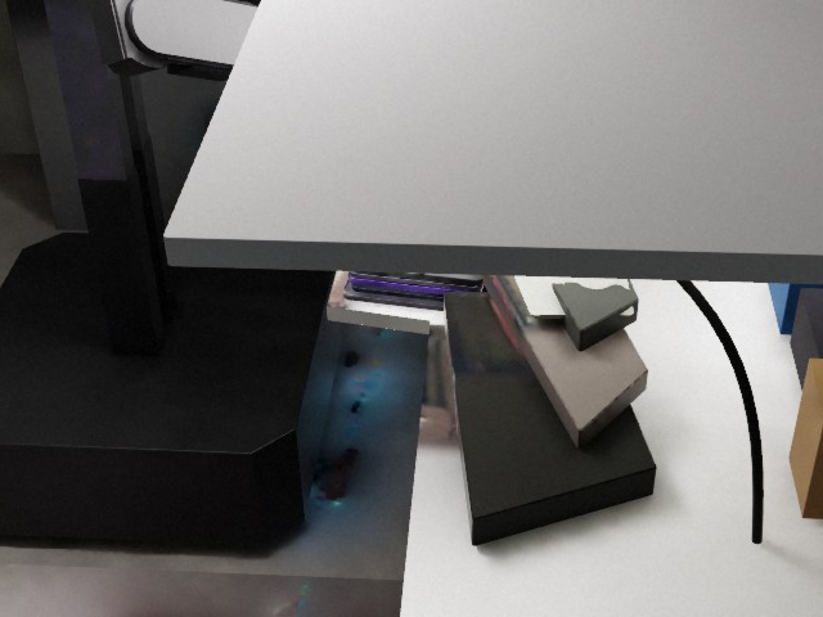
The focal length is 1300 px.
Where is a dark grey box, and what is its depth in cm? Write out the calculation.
Position in the image: (579, 304)
Opposite edges: (558, 319), (639, 302)
Span in pixels = √((639 − 558)² + (319 − 302)²) = 83 px
Actual span ≈ 8.4 cm
Distance from the camera = focal length × actual span ÷ span in pixels = 1300 × 8.4 ÷ 83 = 131.6 cm
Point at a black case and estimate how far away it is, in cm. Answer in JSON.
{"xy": [535, 490], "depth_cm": 119.4}
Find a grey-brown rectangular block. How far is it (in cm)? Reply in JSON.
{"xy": [574, 375], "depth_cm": 128.5}
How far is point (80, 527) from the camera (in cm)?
216.2
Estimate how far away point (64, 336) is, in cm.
228.0
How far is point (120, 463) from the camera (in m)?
2.07
